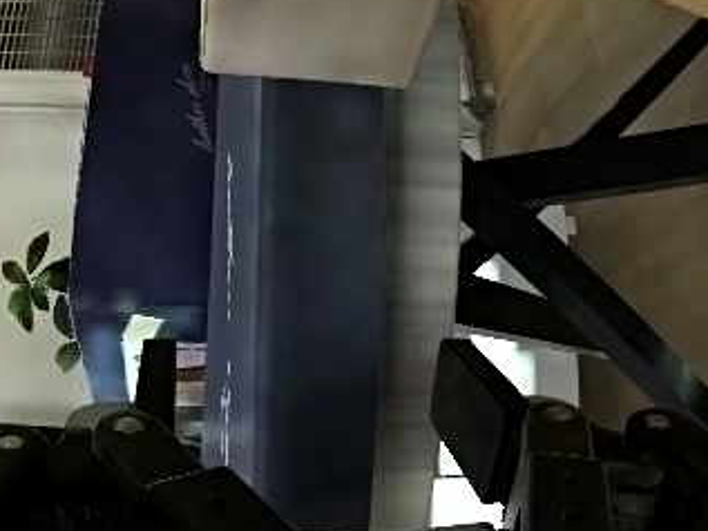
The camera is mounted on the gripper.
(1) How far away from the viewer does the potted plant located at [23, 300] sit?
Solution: 1.273 meters
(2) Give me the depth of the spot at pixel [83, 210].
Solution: 0.447 meters
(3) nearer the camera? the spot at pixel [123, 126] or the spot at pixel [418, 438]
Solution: The spot at pixel [418, 438]
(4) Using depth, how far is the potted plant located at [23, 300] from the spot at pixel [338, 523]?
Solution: 1.263 meters
